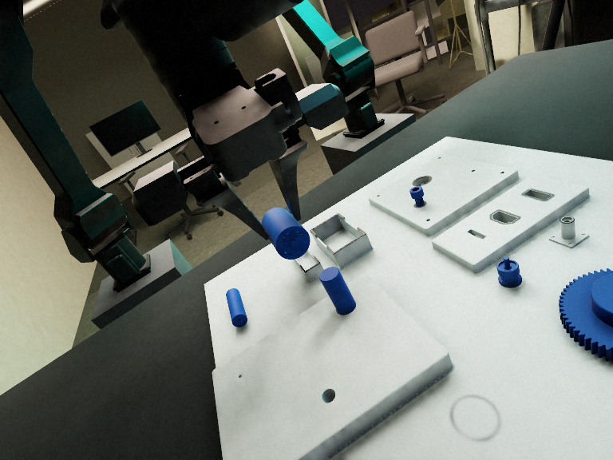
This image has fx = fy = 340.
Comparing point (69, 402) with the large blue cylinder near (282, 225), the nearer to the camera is the large blue cylinder near (282, 225).
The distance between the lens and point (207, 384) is 29.2 cm.
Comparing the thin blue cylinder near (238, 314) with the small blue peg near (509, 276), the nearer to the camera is the small blue peg.
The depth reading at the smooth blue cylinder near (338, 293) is 25.1 cm.
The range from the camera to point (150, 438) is 27.1 cm.
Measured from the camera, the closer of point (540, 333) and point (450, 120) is point (540, 333).
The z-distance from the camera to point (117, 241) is 54.0 cm.
